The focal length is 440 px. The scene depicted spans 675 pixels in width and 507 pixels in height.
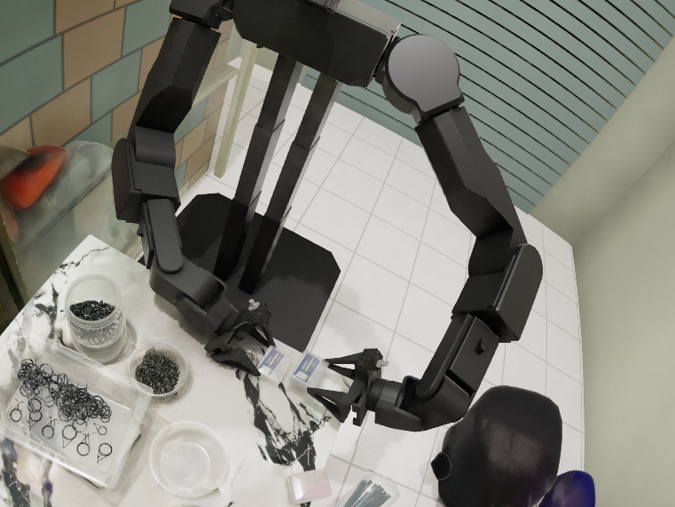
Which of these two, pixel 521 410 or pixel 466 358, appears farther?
pixel 521 410

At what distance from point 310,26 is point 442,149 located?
0.951ft

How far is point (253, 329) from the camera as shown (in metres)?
0.776

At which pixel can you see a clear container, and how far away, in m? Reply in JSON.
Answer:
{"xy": [109, 325], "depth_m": 0.566}

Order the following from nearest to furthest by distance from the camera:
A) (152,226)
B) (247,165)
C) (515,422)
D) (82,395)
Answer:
(82,395) < (152,226) < (247,165) < (515,422)

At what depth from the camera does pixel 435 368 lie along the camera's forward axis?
62.4 cm

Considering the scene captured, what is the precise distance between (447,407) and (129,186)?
2.042 feet

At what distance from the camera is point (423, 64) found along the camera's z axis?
0.643m

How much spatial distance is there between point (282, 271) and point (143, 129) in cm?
80.6

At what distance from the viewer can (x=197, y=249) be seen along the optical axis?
4.625 ft

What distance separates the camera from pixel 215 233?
1.479m

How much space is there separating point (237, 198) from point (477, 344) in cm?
73.4

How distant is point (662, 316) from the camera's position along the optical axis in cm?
176.4

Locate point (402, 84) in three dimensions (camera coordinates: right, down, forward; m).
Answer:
(0.104, -0.263, 0.649)

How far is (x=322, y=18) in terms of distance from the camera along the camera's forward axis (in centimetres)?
62.9

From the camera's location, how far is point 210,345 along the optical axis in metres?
0.694

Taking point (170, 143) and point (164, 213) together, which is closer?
point (164, 213)

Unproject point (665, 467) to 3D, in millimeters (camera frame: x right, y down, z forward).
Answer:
(1362, 821, 1288)
